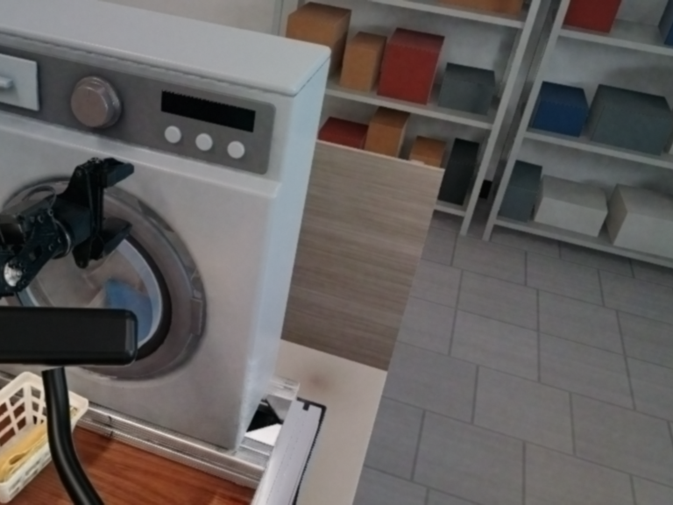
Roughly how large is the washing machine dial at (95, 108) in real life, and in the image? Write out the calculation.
Real size ~ 4.6 cm
Opposite edges: (95, 76), (95, 127)
Apparent size = 127 - 76 = 51 px
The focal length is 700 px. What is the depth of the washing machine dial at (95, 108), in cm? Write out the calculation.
Depth = focal length * real size / apparent size = 700 * 4.6 / 51 = 63.1 cm
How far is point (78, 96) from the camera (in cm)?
65.3
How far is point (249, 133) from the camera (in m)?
0.63
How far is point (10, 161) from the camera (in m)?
0.72
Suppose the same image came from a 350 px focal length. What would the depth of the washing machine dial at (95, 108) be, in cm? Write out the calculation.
Depth = focal length * real size / apparent size = 350 * 4.6 / 51 = 31.6 cm
